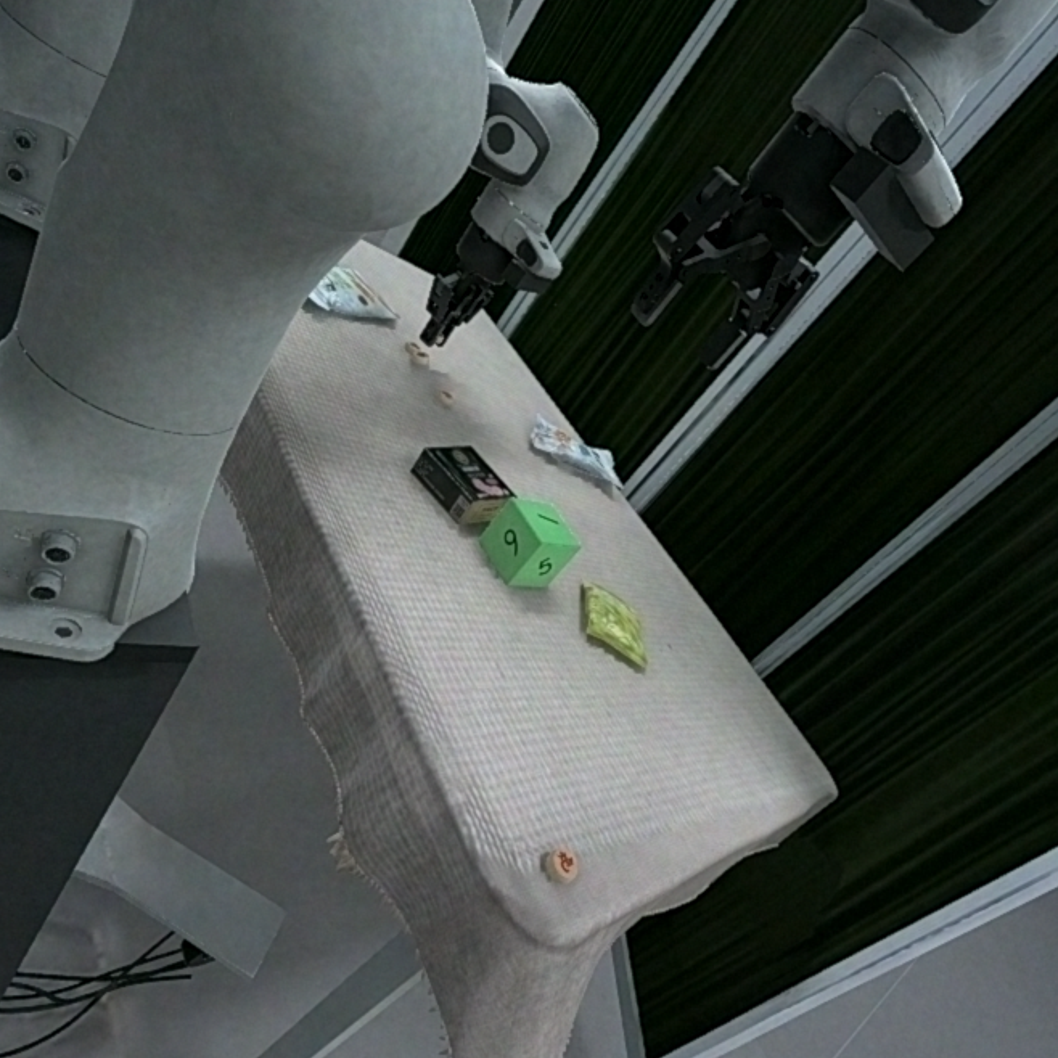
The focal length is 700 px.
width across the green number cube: 94 millimeters
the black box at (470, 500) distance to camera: 759 millimeters
